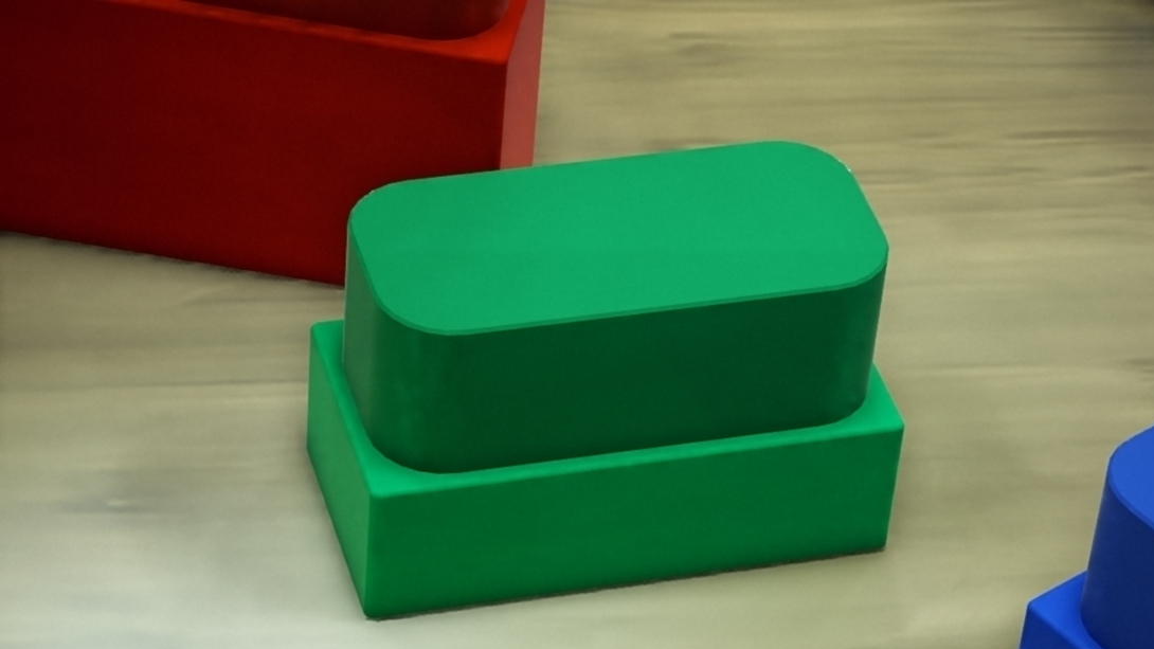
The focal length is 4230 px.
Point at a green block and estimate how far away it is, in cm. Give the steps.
Location: (607, 425)
Endpoints: (308, 408), (875, 345)
Apparent span = sqrt((875 - 308)^2 + (408 - 345)^2) = 570 px
Real span: about 6.6 cm
Distance from the camera = focal length * real span / apparent span = 4230 * 6.6 / 570 = 49.0 cm
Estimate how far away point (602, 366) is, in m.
0.469
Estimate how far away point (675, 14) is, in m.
0.579
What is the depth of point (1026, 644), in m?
0.469
